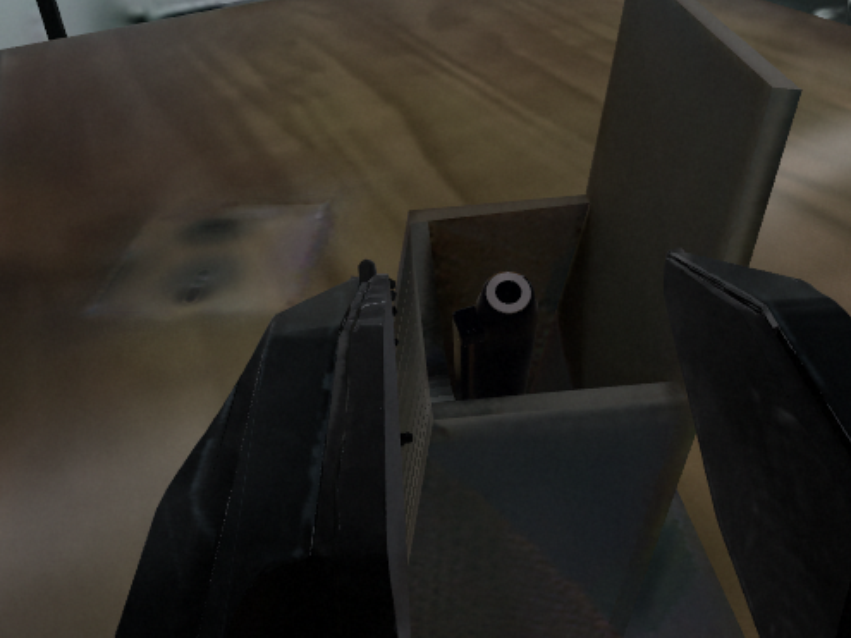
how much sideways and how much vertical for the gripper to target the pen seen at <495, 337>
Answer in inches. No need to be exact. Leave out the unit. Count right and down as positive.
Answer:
[0, 1]
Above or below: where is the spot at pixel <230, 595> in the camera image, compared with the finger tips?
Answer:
below
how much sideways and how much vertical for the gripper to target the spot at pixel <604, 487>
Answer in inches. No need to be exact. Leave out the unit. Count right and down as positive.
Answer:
[1, 3]
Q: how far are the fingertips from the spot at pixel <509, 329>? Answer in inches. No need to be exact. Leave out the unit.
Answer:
1
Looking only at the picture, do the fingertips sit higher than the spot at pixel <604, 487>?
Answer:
yes
